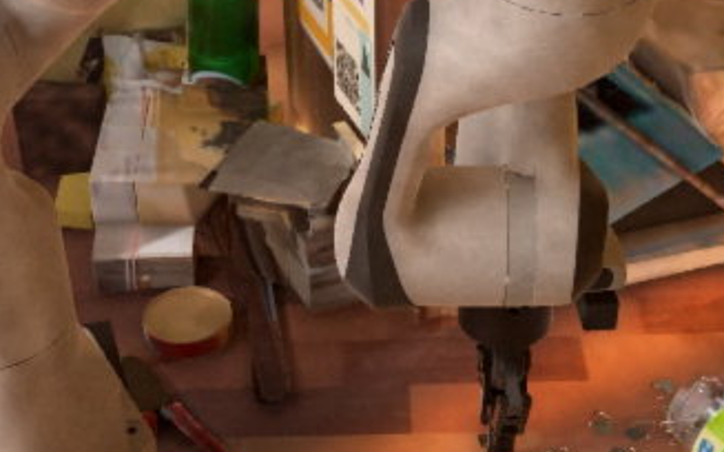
From the lens, the flat carton at (127, 129) is about 149 centimetres away.
The estimated depth of the small white carton at (116, 249) from the camera is 140 centimetres.
The z-distance from the camera to the spot at (645, 399) is 127 centimetres.
In this image, the depth of the round lid at (200, 326) is roughly 133 centimetres.
distance from the flat carton at (127, 129) to the round lid at (200, 326) is roughly 26 centimetres
